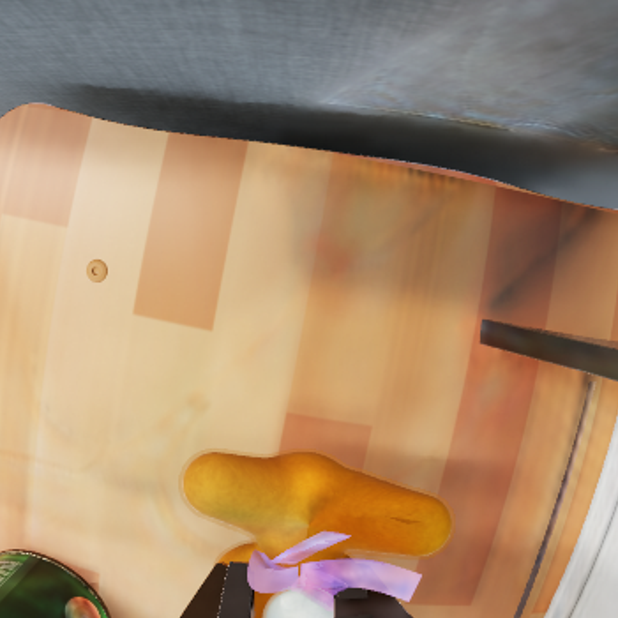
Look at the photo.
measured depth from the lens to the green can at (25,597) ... 152 mm
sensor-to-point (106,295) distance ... 177 mm
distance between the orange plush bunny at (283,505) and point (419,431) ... 83 mm
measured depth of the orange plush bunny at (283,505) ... 113 mm
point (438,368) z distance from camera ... 182 mm
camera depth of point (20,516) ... 181 mm
